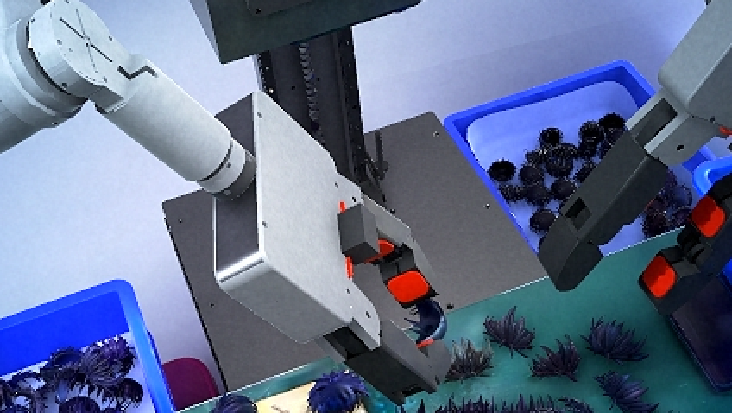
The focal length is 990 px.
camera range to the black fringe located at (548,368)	1.06 metres
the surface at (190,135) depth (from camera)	0.67 metres
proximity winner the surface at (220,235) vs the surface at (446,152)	The surface at (220,235)
